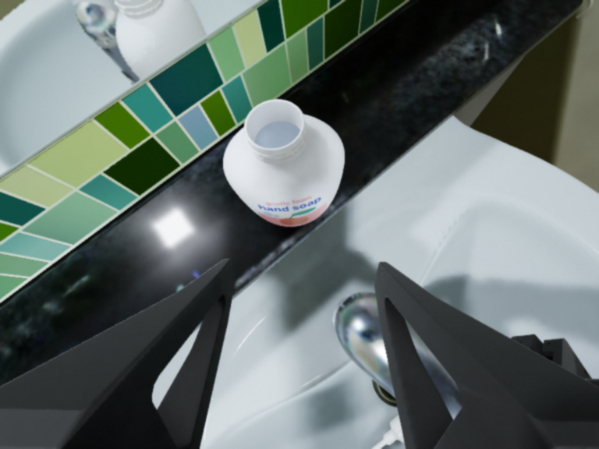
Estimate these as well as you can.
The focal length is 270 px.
Measured point to point, the white soap bottle seen at (310, 161) and the point at (225, 157) are 5.8cm apart.
In the comparison between the point at (278, 365) and the white soap bottle seen at (310, 161), the closer to the camera is the white soap bottle seen at (310, 161).
The point at (91, 103) lies at roughly 16.8cm from the camera.
Between the point at (298, 311) and the point at (417, 437), the one lying at greater depth is the point at (298, 311).
The real-world distance between the point at (48, 44) and the point at (160, 9) is approximately 5.9cm.
The depth of the point at (225, 157) is 18.2cm.
Measured in 3D, the distance from the point at (298, 311) to the point at (417, 437) is 21.5cm.
The point at (160, 9) lies at roughly 15.6cm from the camera.
